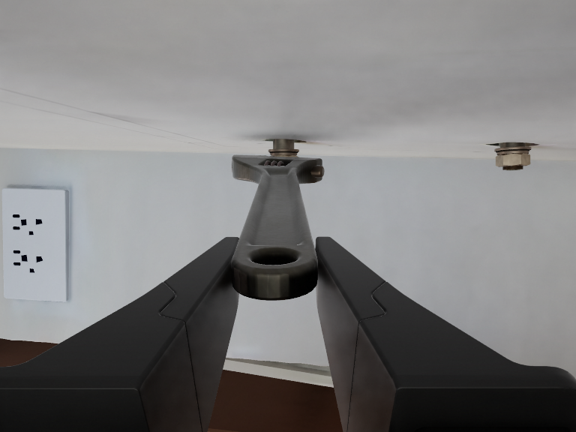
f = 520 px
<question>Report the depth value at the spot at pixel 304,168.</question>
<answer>about 26.6 centimeters</answer>
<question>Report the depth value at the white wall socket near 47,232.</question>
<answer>about 53.3 centimeters</answer>
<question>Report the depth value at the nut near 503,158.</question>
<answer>about 29.0 centimeters</answer>
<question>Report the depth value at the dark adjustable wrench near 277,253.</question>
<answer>about 13.1 centimeters</answer>
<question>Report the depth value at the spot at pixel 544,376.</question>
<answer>about 7.4 centimeters</answer>
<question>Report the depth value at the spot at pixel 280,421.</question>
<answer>about 126.0 centimeters</answer>
